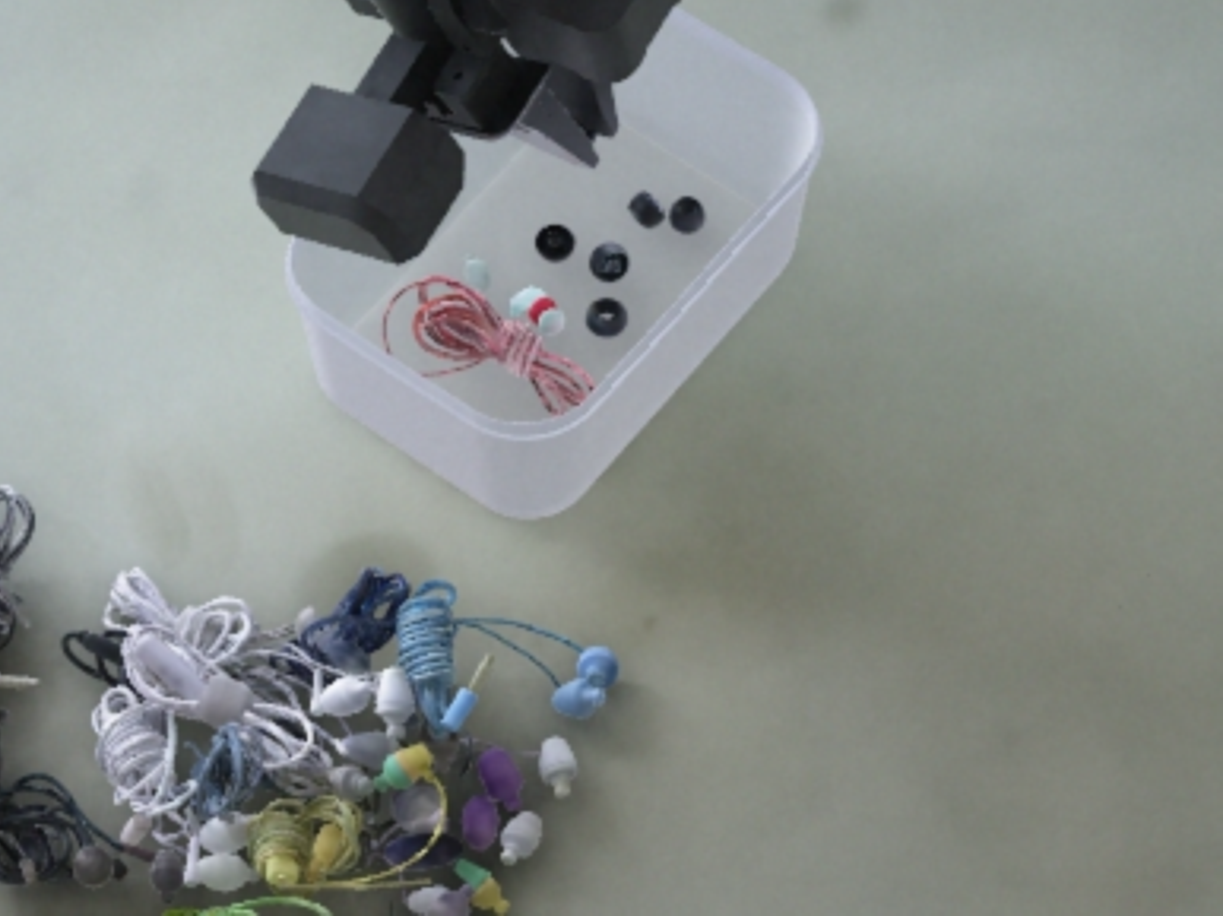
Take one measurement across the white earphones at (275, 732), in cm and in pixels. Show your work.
Real size ≈ 8.5 cm
Opposite edges: (127, 660), (373, 780)
Size in the image = √((373 − 127)² + (780 − 660)²) = 274 px
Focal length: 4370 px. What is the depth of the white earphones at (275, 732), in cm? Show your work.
Distance = focal length × real size / size in the image = 4370 × 8.5 / 274 = 135.6 cm
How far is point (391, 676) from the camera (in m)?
1.35
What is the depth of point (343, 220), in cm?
131.3
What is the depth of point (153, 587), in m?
1.40
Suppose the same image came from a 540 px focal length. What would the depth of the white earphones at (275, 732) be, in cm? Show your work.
Distance = focal length × real size / size in the image = 540 × 8.5 / 274 = 16.8 cm
